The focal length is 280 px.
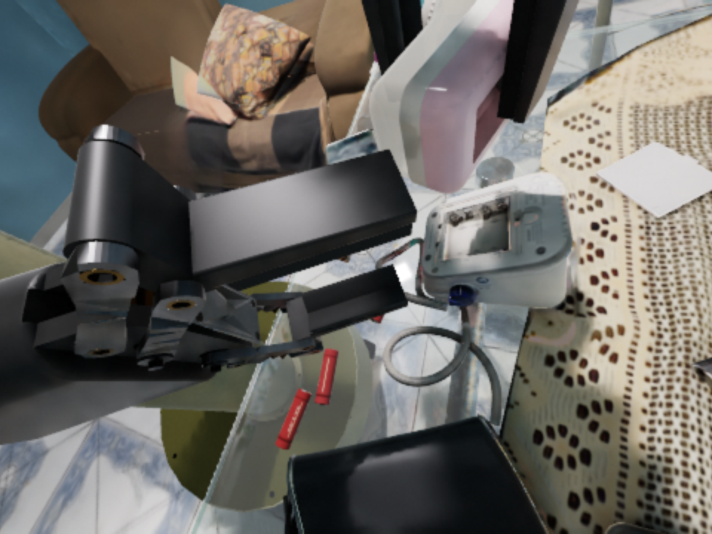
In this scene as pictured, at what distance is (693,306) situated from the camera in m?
0.224

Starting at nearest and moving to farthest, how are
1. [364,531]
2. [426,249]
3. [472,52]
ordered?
1. [472,52]
2. [364,531]
3. [426,249]

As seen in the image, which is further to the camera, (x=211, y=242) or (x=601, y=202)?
(x=601, y=202)

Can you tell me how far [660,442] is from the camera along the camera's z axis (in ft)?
0.639

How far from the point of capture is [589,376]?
223mm

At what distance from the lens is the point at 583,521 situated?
0.619 feet

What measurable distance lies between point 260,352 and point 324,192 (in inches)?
3.86

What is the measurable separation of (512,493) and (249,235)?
0.721 feet

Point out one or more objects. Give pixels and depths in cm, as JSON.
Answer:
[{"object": "red battery", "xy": [297, 411], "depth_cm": 26.0}, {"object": "patterned cushion", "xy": [255, 58], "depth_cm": 114.7}, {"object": "flat white square", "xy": [666, 174], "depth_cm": 27.3}, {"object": "grey tube", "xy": [463, 300], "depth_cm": 24.0}, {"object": "white blood pressure monitor", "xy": [528, 245], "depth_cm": 21.1}]

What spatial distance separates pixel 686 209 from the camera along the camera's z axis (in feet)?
0.846

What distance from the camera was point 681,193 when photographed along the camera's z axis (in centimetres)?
26.1

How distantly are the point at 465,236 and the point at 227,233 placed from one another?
238 mm

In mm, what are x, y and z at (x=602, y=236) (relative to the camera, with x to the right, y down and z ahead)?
(232, -29, 268)

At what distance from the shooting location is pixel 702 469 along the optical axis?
18.4 centimetres

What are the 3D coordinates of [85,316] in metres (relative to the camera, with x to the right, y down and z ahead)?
(-0.059, 0.011, 0.062)

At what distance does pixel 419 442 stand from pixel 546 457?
0.095m

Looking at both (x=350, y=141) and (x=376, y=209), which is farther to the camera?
(x=350, y=141)

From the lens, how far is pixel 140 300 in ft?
0.315
